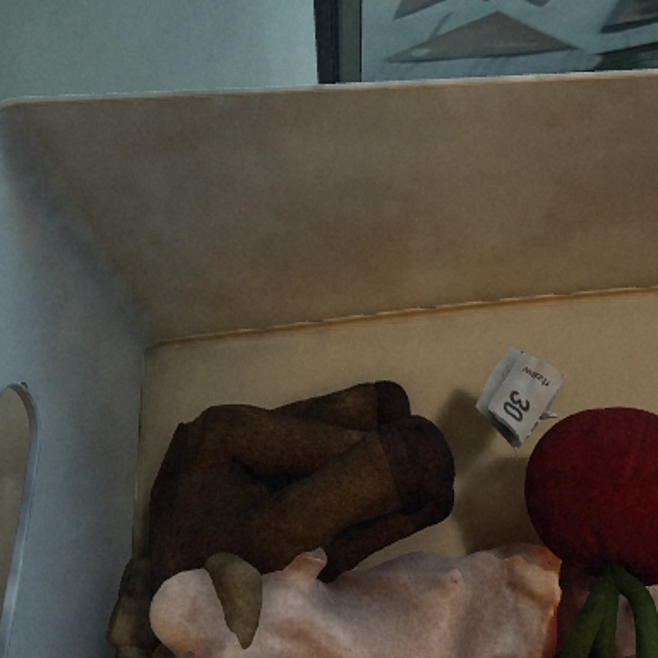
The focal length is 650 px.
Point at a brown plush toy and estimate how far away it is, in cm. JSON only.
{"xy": [352, 432], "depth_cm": 28.0}
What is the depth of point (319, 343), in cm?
36.8
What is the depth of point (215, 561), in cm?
23.4
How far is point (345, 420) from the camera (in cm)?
31.8
